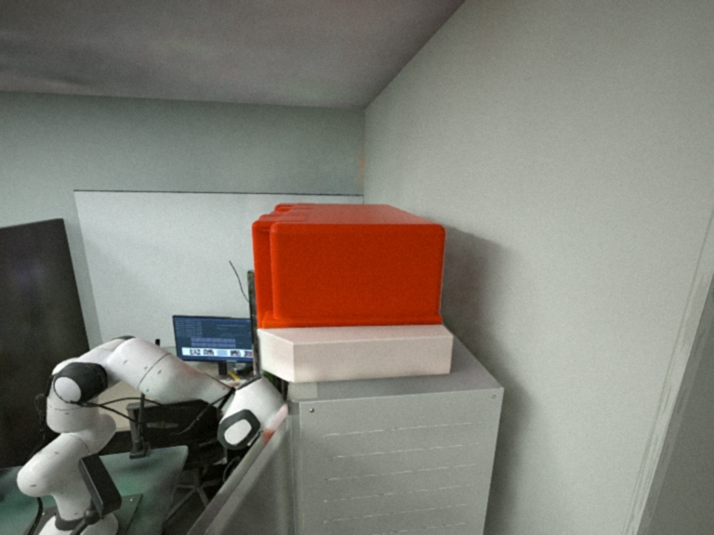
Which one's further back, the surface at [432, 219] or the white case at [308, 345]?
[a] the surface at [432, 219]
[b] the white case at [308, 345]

[a]

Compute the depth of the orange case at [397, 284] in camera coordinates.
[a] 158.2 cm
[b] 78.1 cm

[b]

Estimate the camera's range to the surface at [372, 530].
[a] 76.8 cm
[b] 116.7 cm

[a]

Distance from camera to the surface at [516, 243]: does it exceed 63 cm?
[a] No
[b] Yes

[b]

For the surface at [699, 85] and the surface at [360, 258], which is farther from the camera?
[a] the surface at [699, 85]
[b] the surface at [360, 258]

[b]

